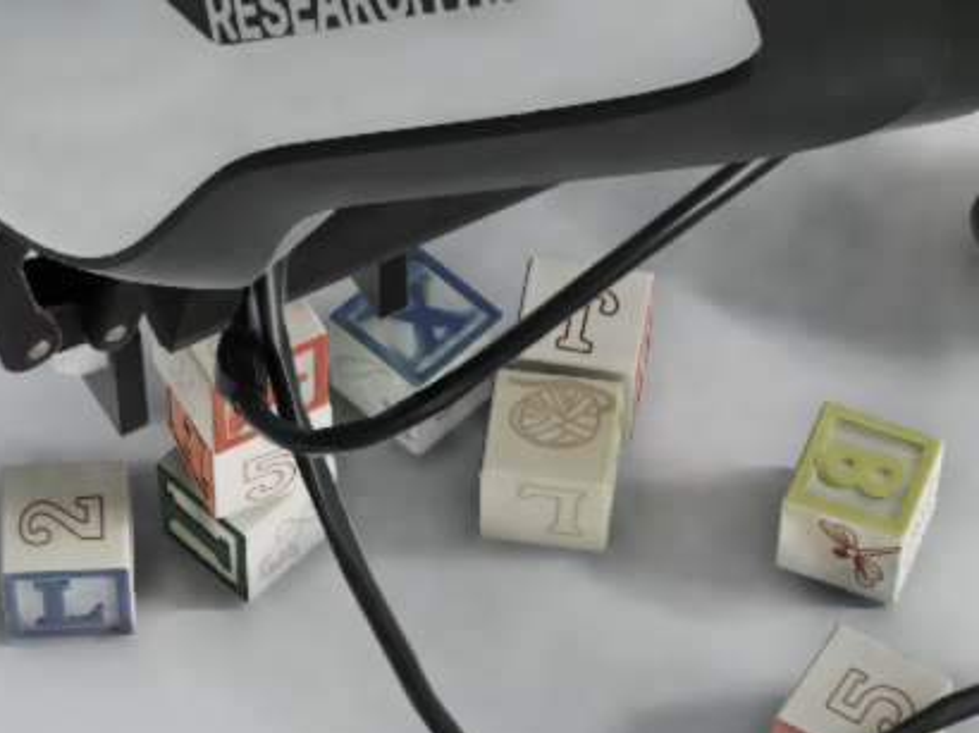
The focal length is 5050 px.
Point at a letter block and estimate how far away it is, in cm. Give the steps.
Location: (848, 524)
Edge pixels: (831, 584), (885, 420)
Size in pixels = sqrt((885 - 831)^2 + (584 - 420)^2) = 173 px
Physical size: about 4.1 cm
Depth = focal length * physical size / size in pixels = 5050 * 4.1 / 173 = 119.7 cm
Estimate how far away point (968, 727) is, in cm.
117.5
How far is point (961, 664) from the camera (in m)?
1.184
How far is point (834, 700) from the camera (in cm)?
114.4
